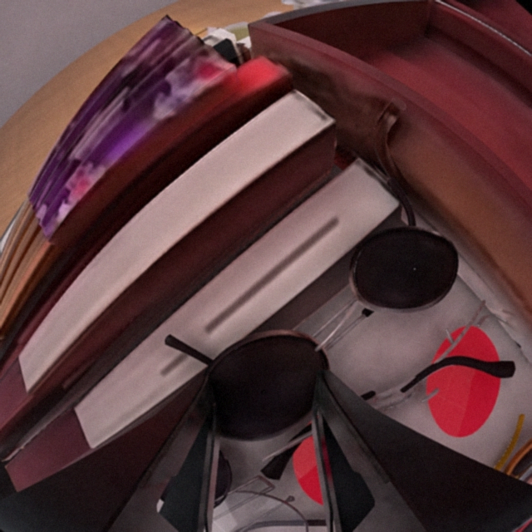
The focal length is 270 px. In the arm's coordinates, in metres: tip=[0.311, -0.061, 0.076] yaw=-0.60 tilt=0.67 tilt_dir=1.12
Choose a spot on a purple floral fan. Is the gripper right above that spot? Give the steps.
Purple floral fan: at (198, 80)
Where the gripper would land: (271, 377)
Gap right in the picture ≈ -0.014 m
Gap up in the picture ≈ 0.104 m
Picture right, in the arm's axes = (cos(yaw), sin(yaw)) = (cos(-0.60), sin(-0.60)) = (0.825, -0.565)
Picture up, in the arm's axes = (-sin(yaw), cos(yaw)) = (0.565, 0.825)
Move = gap right · picture right + gap up · picture up = -0.014 · (0.825, -0.565) + 0.104 · (0.565, 0.825) = (0.047, 0.094) m
Goal = tip + move = (0.311, -0.061) + (0.047, 0.094) = (0.358, 0.033) m
Distance to move = √(0.047² + 0.094²) = 0.105 m
Lined up (within 0.02 m)? 0.105 ≥ 0.02, so no
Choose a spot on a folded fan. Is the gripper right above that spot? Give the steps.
Folded fan: at (249, 179)
Where the gripper would land: (271, 377)
Gap right in the picture ≈ 0.001 m
Gap up in the picture ≈ 0.067 m
Picture right, in the arm's axes = (cos(yaw), sin(yaw)) = (cos(-0.60), sin(-0.60)) = (0.825, -0.565)
Picture up, in the arm's axes = (-sin(yaw), cos(yaw)) = (0.565, 0.825)
Move = gap right · picture right + gap up · picture up = 0.001 · (0.825, -0.565) + 0.067 · (0.565, 0.825) = (0.039, 0.055) m
Goal = tip + move = (0.311, -0.061) + (0.039, 0.055) = (0.350, -0.006) m
Distance to move = √(0.039² + 0.055²) = 0.067 m
Lined up (within 0.02 m)? 0.067 ≥ 0.02, so no
